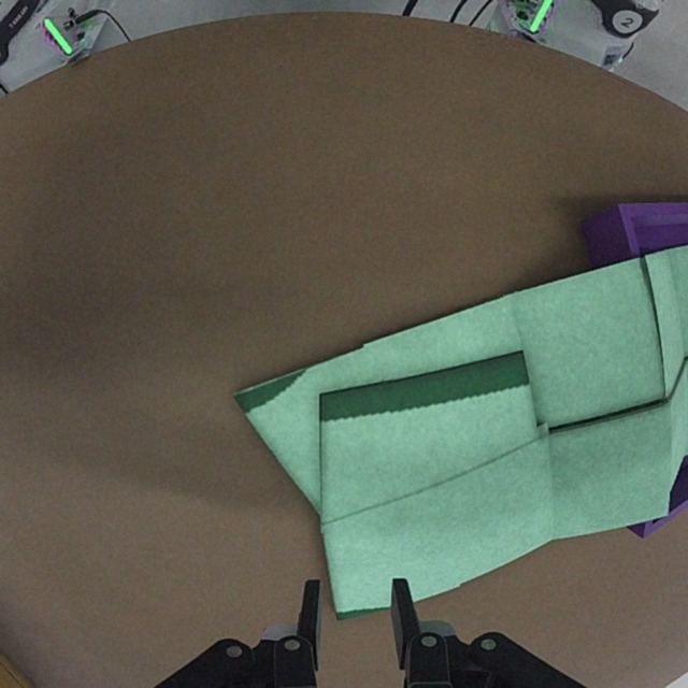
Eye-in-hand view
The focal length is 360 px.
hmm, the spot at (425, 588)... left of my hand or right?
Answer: Right
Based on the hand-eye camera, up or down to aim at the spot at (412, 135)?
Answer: Up
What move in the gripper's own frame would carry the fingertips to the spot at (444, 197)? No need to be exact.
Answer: Right by 5 cm, then up by 19 cm, then forward by 6 cm
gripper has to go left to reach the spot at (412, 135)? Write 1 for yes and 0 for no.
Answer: 0
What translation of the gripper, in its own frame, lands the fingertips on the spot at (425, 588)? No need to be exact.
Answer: Right by 4 cm, then down by 4 cm, then forward by 5 cm
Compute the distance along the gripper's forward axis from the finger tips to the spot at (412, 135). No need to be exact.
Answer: 6 cm
